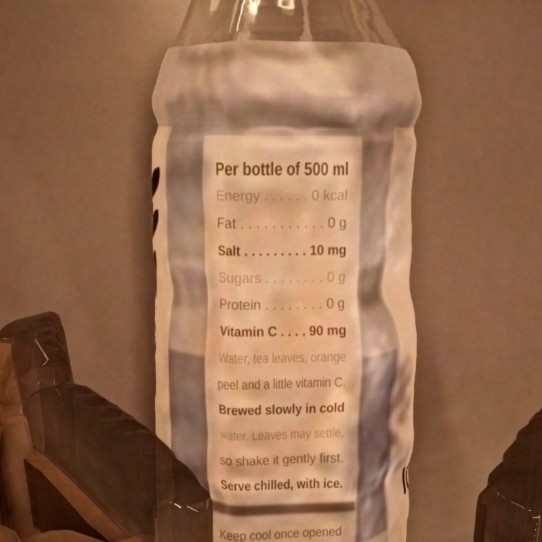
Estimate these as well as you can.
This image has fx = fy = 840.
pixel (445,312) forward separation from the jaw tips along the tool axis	2.0 inches
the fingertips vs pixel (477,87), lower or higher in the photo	Lower
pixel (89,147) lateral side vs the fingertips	Left
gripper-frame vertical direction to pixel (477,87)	Up
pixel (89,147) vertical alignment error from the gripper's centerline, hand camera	Up 1.2 inches
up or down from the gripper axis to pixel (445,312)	Down
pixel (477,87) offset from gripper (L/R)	Right 2.0 inches
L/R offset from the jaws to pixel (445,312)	Right 1.7 inches
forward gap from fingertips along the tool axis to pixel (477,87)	2.8 inches
